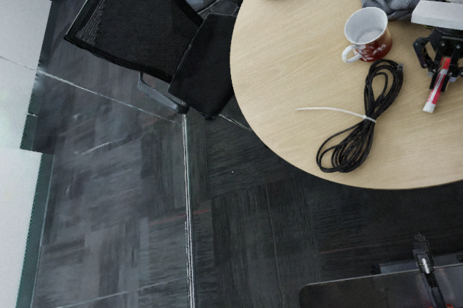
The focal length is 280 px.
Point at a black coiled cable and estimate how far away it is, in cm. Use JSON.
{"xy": [369, 116], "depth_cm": 62.1}
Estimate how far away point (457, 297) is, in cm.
35.5
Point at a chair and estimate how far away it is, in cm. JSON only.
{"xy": [145, 31], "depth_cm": 132.7}
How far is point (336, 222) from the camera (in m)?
1.342
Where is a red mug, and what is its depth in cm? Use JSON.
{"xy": [363, 29], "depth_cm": 70.9}
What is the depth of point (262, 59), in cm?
87.4
